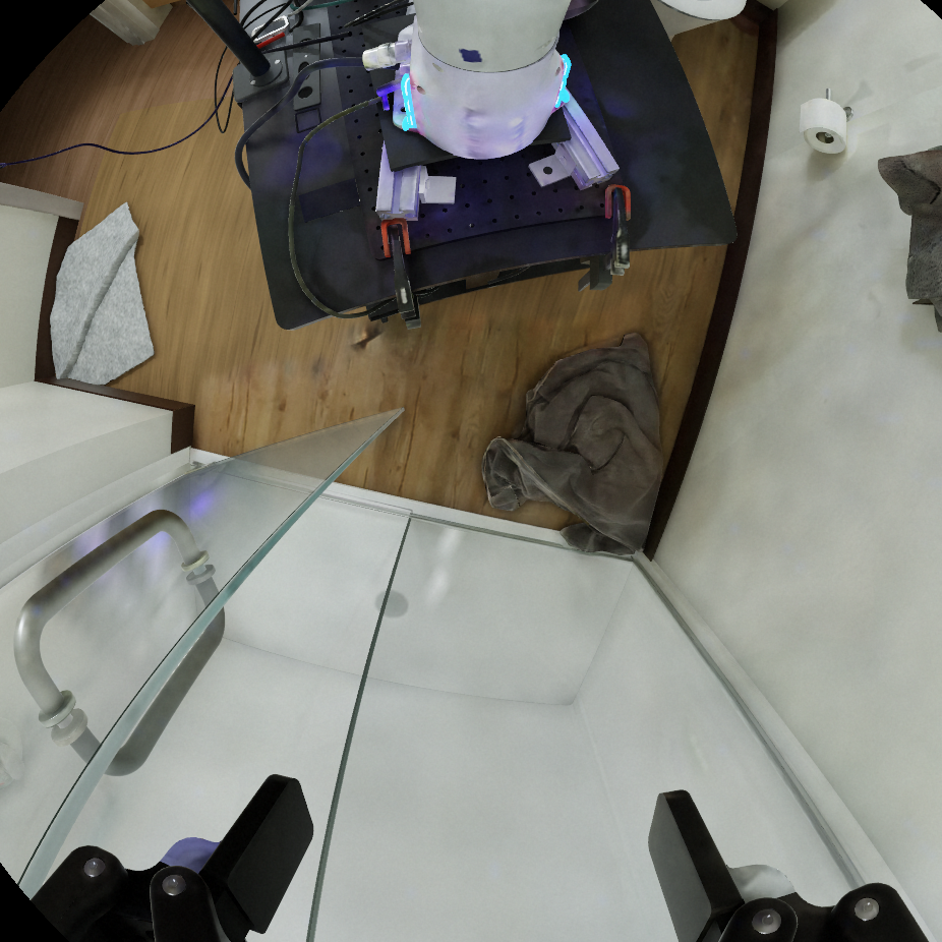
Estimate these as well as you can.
My fingers vs the spot at pixel <466, 114>: how far apart, left to right?
0.031 metres left
Determine the lateral and vertical displacement of the end effector required to align it with the spot at pixel <516, 1> in the gripper's own frame.
0.011 metres right and 0.360 metres up
How far is it, along the gripper's heading, from the fingertips to the spot at pixel <466, 114>?
0.212 metres
